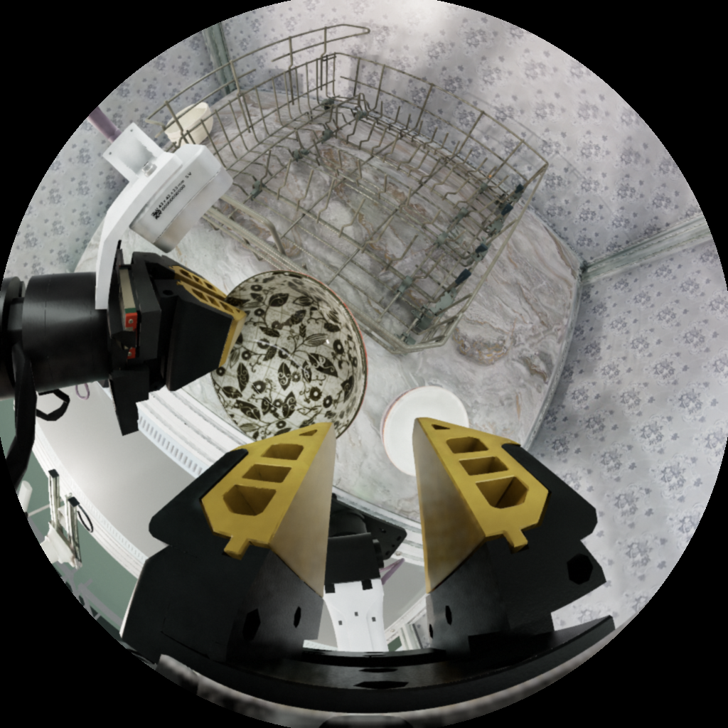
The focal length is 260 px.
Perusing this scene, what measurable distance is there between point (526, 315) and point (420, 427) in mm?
462

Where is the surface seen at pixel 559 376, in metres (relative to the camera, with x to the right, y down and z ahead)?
(0.460, 0.029, 0.478)

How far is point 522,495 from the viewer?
0.140ft

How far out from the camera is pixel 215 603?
1.8 cm

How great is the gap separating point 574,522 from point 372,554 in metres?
0.262

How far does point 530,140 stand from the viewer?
0.970 feet

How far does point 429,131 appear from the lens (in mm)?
410

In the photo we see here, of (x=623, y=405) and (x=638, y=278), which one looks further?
(x=638, y=278)

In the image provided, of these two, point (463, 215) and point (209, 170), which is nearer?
point (209, 170)

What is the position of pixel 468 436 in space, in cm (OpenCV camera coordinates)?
(3.1, 2.2, 7.0)

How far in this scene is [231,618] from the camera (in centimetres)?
1.7

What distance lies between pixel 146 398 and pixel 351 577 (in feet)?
0.812

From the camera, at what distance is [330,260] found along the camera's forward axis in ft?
1.256

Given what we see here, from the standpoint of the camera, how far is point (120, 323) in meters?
0.064

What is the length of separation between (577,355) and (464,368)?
0.339 meters

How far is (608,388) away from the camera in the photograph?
0.332m

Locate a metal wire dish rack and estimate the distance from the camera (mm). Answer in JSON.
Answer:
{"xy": [444, 304], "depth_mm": 316}

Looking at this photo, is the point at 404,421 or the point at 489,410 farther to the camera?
the point at 489,410
